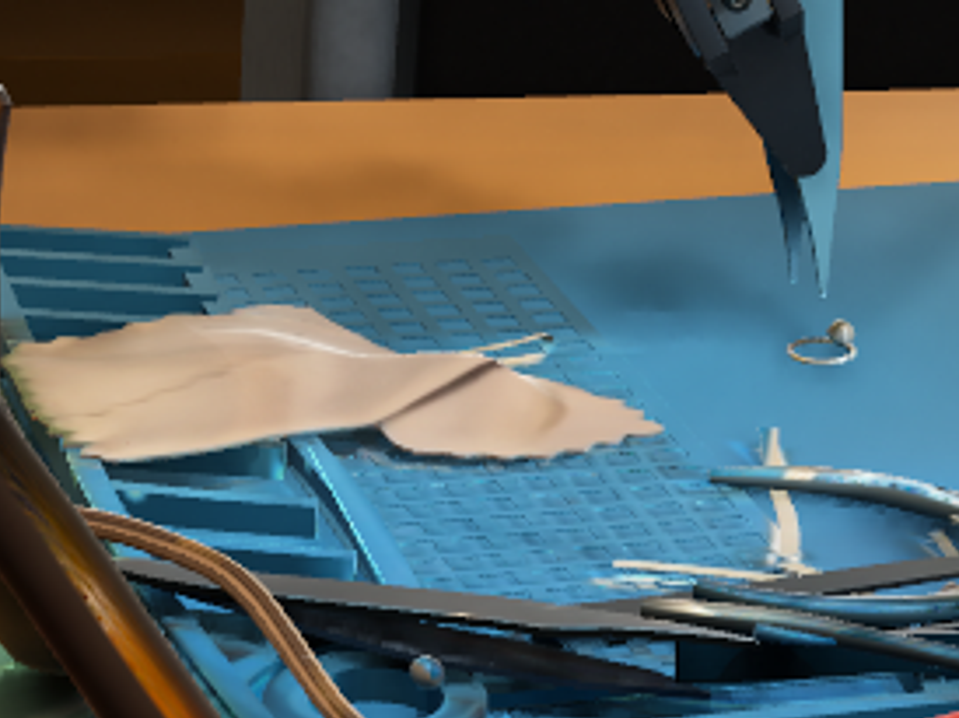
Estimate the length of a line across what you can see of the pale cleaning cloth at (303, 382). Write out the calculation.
Actual span: about 9.8 cm
Endpoints: (14, 385), (548, 380)
Span in the image = sqrt((548 - 14)^2 + (385 - 380)^2) = 534 px
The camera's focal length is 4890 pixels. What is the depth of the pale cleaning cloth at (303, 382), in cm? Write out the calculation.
Distance = focal length * actual span / span in the image = 4890 * 9.8 / 534 = 89.7 cm
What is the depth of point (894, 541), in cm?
83.2
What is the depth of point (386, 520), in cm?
83.2
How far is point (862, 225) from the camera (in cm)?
98.7
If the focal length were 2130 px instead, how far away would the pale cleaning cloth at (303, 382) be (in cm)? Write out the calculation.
Distance = focal length * actual span / span in the image = 2130 * 9.8 / 534 = 39.1 cm
